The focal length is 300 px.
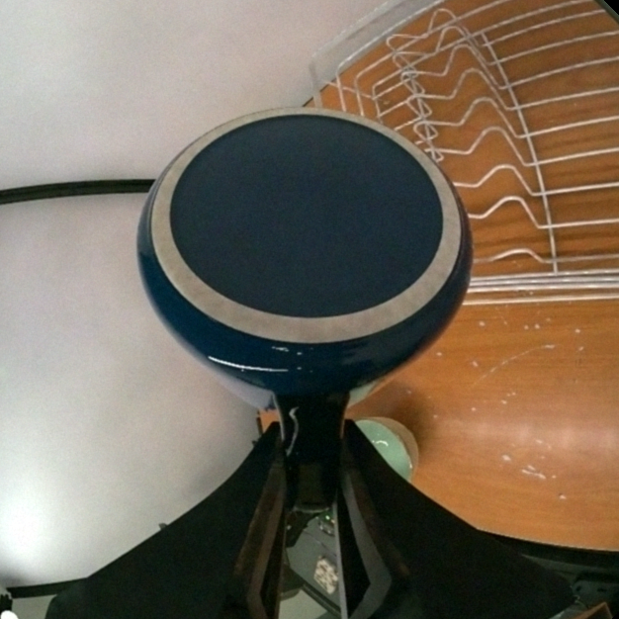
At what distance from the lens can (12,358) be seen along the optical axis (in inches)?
17.21

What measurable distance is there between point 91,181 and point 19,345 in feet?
1.401

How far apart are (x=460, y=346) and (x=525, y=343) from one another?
0.080m

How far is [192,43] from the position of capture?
28.1 centimetres

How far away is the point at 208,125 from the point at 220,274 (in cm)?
60.5

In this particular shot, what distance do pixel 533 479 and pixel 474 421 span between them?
4.26 inches

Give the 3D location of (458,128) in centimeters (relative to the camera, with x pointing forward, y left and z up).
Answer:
(27.4, -17.2, 20.7)

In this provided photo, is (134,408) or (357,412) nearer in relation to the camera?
(357,412)

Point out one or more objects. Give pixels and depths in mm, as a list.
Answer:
- white wire dish rack (316,57): 273 mm
- dark blue mug (273,220): 58 mm

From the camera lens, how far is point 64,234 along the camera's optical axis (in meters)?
0.537

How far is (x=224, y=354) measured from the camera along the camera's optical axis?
1.95 inches

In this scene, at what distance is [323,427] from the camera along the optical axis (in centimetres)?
5.7

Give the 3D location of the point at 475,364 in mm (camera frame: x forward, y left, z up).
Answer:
(304, -189, -61)

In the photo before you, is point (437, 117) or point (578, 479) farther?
point (437, 117)

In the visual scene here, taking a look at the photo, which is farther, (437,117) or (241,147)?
(437,117)

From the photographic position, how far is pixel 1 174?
0.359 m

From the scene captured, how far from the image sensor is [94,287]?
58.3 centimetres

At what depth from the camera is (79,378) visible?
0.541m
